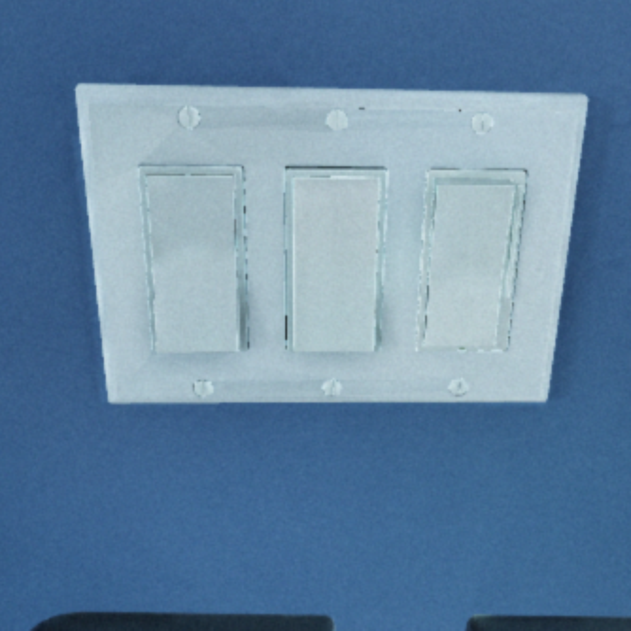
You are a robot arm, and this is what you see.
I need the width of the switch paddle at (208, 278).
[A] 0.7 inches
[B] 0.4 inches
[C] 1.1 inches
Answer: [C] 1.1 inches
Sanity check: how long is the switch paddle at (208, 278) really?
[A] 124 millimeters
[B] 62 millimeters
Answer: [B] 62 millimeters
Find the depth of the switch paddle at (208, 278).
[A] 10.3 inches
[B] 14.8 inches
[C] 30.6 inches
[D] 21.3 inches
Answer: [A] 10.3 inches
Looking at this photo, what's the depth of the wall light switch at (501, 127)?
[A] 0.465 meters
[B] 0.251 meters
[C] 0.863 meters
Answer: [B] 0.251 meters
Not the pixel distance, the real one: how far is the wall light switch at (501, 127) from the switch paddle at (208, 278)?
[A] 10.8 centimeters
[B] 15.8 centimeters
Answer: [A] 10.8 centimeters
